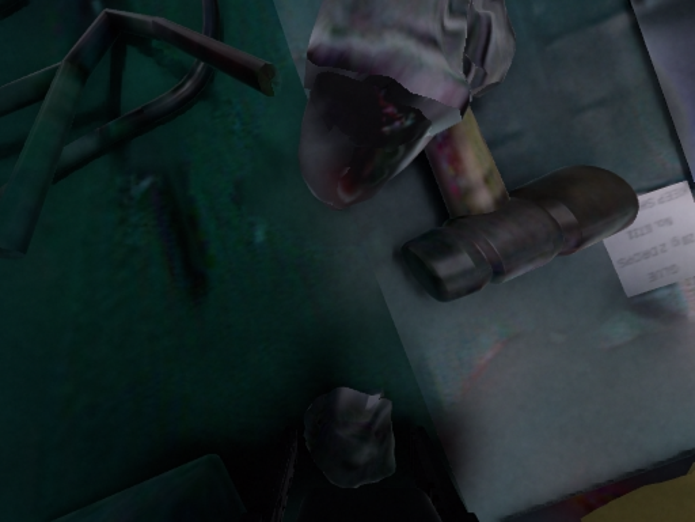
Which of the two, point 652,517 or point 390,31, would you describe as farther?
point 652,517

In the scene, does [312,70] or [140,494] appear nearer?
[312,70]

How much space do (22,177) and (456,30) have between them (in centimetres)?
14.3

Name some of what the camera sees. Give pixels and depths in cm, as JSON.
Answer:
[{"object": "wooden handled hammer", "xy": [458, 254], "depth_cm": 8.3}]

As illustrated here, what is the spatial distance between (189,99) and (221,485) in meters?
0.189

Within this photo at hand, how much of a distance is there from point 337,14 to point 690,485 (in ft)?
0.839

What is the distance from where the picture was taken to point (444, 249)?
0.278ft

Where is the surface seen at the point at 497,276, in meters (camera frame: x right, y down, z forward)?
(0.060, 0.006, 0.086)

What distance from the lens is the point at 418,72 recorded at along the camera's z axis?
7.1 cm

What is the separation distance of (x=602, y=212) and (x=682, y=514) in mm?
144

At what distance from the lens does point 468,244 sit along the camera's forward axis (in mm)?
84

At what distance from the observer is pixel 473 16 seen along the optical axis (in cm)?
7.9

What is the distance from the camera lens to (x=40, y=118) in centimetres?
7.3

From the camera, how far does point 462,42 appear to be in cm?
7.2

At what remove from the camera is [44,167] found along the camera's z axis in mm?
68

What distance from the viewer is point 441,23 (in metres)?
0.072

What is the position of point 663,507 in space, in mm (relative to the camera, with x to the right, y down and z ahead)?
(147, 115, 101)

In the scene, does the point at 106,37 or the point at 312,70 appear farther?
the point at 106,37
